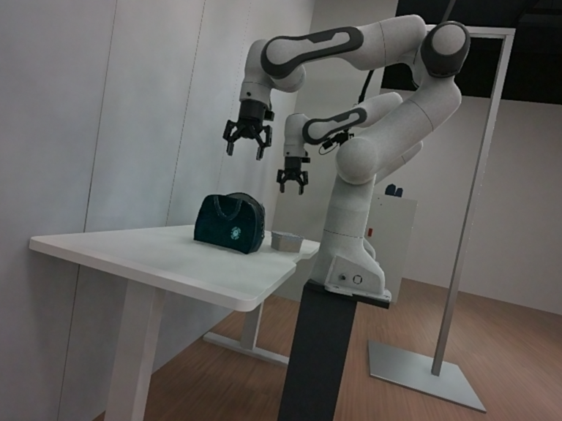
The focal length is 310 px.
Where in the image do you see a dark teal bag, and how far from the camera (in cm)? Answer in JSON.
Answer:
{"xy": [238, 221], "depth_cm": 104.8}

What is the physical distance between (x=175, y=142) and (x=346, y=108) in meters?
1.907

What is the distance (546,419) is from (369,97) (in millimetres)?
2450

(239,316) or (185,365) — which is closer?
(185,365)

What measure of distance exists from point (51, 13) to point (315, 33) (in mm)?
620

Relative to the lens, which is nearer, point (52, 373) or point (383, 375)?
point (52, 373)

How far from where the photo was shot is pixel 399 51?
78.2 cm

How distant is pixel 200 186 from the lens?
1.502 m

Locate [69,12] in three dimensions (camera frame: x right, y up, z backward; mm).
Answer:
(-516, 485, -750)

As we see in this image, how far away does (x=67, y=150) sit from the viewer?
0.814 metres

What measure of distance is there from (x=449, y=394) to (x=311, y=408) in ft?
4.400

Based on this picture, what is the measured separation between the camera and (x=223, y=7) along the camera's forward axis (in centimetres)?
139.2

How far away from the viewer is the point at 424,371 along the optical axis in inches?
74.98

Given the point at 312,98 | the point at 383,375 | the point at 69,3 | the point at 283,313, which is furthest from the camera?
the point at 312,98

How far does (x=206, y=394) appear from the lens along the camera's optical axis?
135.2 cm

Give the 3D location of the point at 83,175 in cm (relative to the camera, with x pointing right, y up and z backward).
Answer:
(-56.2, 10.1, -87.2)

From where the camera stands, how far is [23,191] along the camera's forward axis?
0.729 metres

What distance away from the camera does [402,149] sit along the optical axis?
77.5cm

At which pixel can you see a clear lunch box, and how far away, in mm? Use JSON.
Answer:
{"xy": [282, 246], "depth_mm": 1212}
